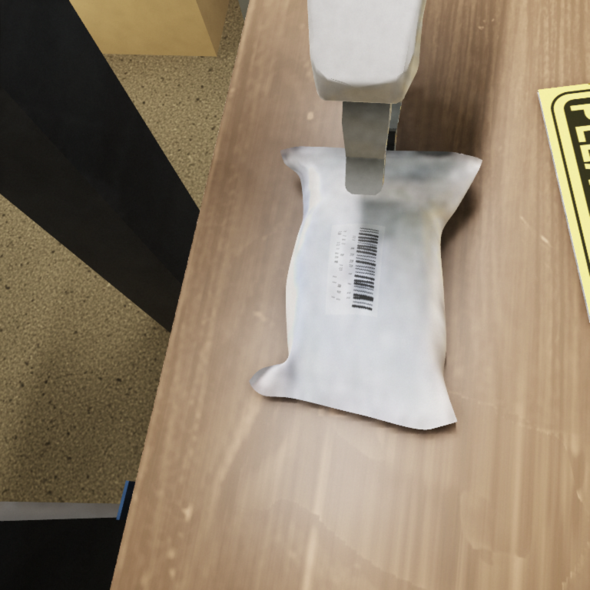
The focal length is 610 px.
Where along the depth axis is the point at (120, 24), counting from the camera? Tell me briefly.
Depth: 1.564 m.
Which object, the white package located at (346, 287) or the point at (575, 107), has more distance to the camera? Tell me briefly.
The point at (575, 107) is farther.
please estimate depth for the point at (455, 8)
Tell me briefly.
0.446 m.
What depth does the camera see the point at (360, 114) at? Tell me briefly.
Close to 0.270 m.
